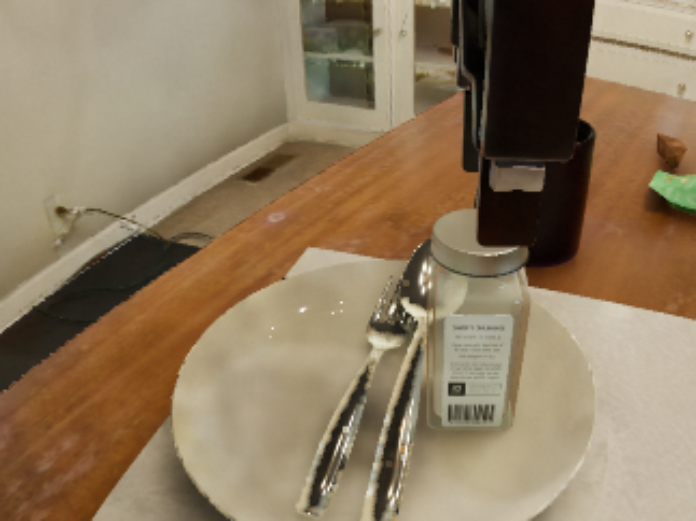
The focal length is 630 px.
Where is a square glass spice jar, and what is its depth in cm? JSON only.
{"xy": [468, 367], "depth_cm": 28.9}
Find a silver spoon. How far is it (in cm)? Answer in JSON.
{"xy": [406, 401], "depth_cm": 31.0}
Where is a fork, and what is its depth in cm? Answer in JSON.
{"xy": [328, 446], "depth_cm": 30.3}
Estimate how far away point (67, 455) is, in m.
0.318
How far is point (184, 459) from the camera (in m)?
0.277
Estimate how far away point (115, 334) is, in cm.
40.1
